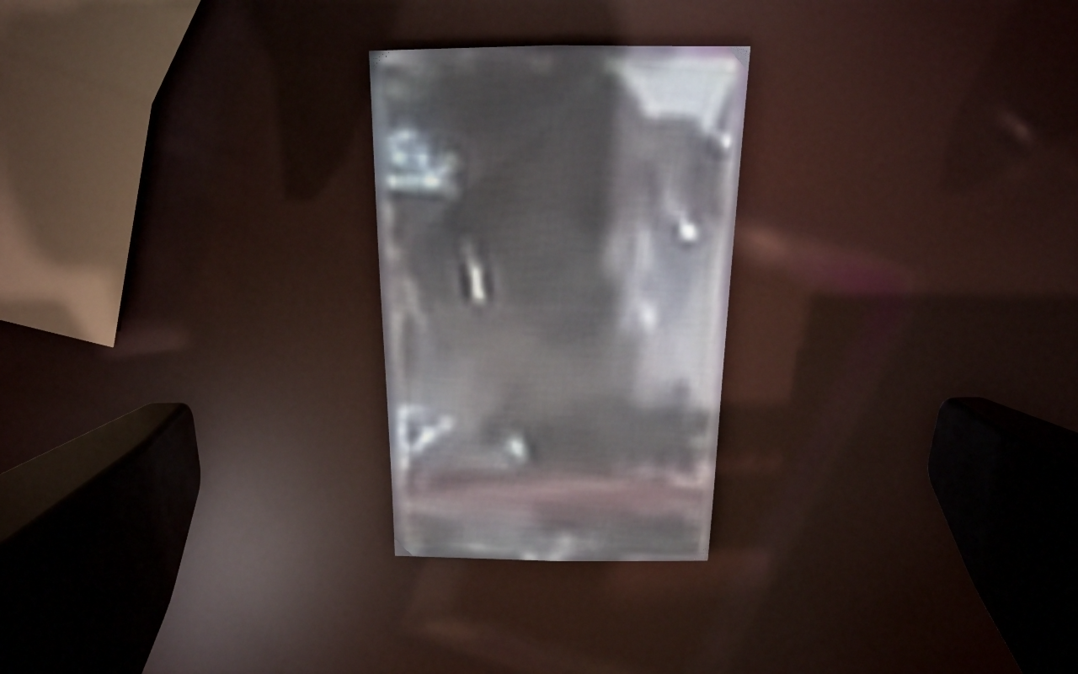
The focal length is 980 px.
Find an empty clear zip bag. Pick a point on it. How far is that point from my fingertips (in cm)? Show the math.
Where the fingertips would meet: at (572, 444), depth ≈ 11.0 cm
Empty clear zip bag: at (561, 164), depth ≈ 12.7 cm
Forward = object depth − fingertip depth = 12.7 − 11.0 = 1.7 cm
Right of the fingertips ≈ -0.1 cm
Down from the fingertips ≈ -3.5 cm
Total distance = √(forward² + right² + down²) = √(1.7² + (-0.1)² + (-3.5)²) = 3.9 cm
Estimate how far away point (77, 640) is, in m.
0.08
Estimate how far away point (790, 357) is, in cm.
14.3
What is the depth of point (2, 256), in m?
0.13
